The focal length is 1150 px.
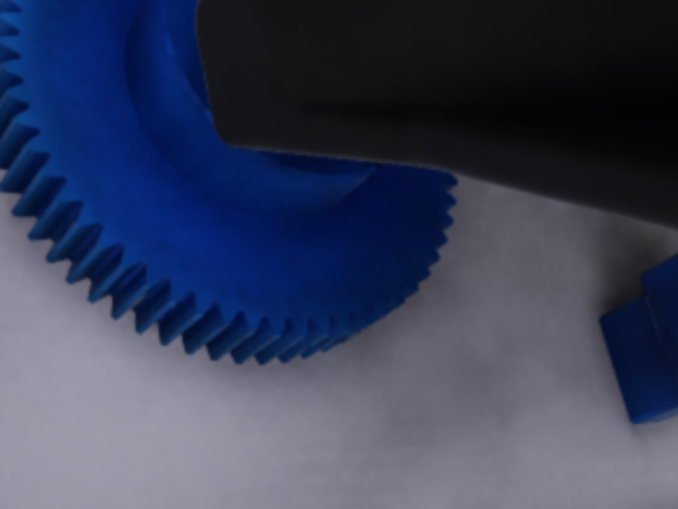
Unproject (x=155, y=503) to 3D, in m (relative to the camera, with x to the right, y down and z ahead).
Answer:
(-0.020, 0.027, 0.122)

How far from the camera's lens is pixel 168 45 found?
12.3 centimetres

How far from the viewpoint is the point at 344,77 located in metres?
0.088

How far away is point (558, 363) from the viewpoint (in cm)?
16.6

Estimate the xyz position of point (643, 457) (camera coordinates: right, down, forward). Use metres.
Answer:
(0.043, 0.029, 0.167)

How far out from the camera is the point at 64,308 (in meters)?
0.126

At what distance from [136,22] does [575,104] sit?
7.2 centimetres

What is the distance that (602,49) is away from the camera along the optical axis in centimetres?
7.1

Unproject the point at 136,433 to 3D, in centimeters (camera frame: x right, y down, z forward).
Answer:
(-2.2, 2.0, 12.4)

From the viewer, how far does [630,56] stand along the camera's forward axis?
70 millimetres

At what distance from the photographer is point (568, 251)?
0.177 meters

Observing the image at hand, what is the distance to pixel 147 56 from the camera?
127 mm

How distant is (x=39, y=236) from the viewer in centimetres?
12.6

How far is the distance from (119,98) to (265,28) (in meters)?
0.042
